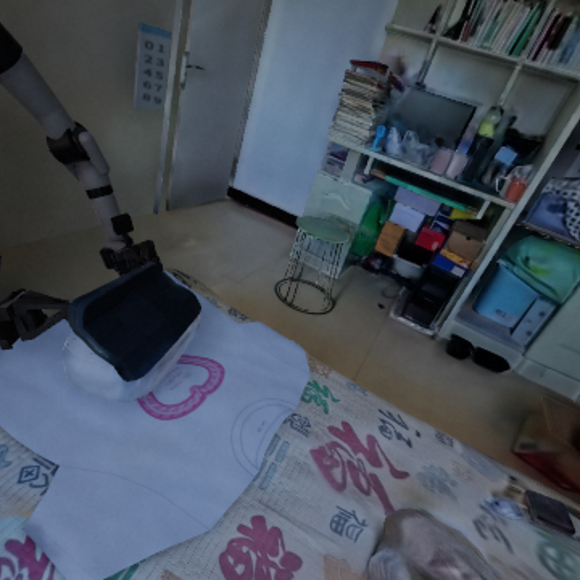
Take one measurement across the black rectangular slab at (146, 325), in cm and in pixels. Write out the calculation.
Actual span ~ 16.3 cm
Endpoints: (104, 285), (170, 347)
Apparent span = sqrt((170 - 104)**2 + (347 - 285)**2) = 91 px
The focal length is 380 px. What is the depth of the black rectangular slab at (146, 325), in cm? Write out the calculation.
Distance from the camera = focal length * actual span / apparent span = 380 * 16.3 / 91 = 68.1 cm
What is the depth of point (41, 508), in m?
0.54
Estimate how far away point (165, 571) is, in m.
0.52
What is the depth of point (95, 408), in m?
0.71
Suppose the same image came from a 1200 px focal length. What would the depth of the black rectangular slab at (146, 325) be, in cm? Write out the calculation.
Distance from the camera = focal length * actual span / apparent span = 1200 * 16.3 / 91 = 214.9 cm
